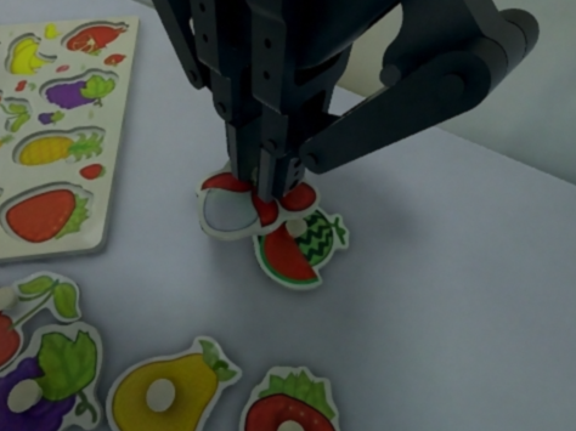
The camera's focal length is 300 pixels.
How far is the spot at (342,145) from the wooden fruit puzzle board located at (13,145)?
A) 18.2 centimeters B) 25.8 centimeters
B
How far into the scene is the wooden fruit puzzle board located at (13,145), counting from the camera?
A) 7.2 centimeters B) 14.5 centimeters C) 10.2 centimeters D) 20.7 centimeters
D
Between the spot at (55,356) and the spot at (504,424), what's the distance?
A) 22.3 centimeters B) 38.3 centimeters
A
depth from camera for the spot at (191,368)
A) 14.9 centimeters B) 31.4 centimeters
A
